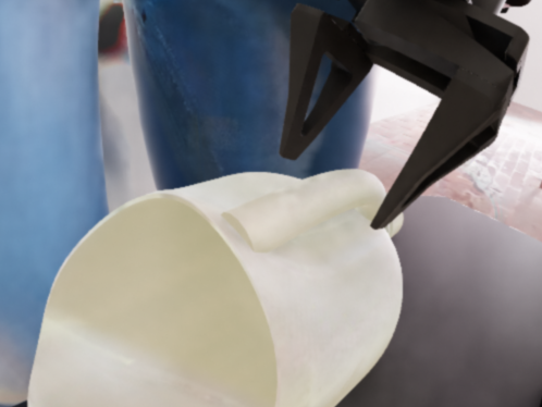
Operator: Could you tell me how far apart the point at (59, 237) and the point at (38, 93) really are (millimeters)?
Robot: 120 mm.
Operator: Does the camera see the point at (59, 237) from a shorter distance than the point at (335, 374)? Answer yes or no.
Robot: No.
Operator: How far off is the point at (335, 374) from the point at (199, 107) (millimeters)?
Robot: 346 mm.
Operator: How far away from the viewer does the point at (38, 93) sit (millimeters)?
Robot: 185 mm.
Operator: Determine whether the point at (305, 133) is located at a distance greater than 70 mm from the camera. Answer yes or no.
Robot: Yes.
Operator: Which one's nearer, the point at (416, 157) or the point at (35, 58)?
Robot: The point at (416, 157).
